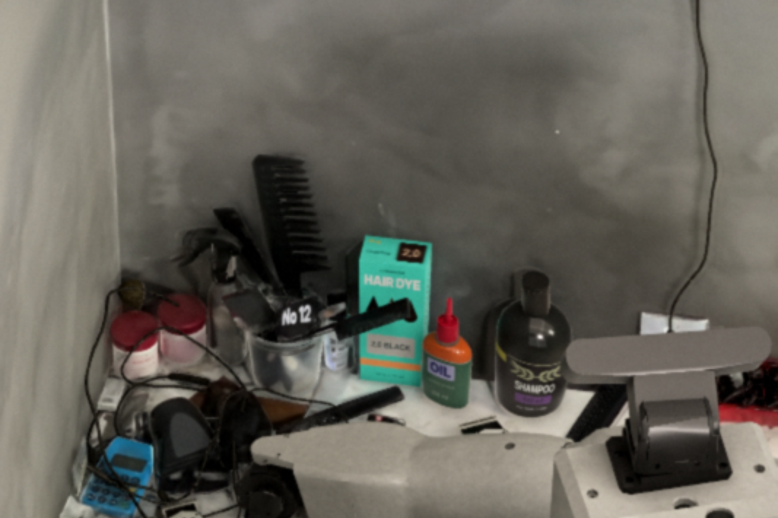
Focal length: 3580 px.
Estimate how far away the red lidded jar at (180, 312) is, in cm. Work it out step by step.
Actual size ≈ 5.9 cm
Opposite edges: (161, 303), (205, 324)
Apparent size = √((205 − 161)² + (324 − 303)²) = 49 px
Depth = focal length × actual size ÷ apparent size = 3580 × 5.9 ÷ 49 = 431.1 cm
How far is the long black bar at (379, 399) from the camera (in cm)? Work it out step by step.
Actual size ≈ 7.6 cm
Opposite edges: (341, 412), (402, 392)
Apparent size = √((402 − 341)² + (412 − 392)²) = 64 px
Depth = focal length × actual size ÷ apparent size = 3580 × 7.6 ÷ 64 = 425.1 cm
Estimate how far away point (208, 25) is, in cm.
383.4
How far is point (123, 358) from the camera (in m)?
4.082
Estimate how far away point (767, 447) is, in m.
3.091
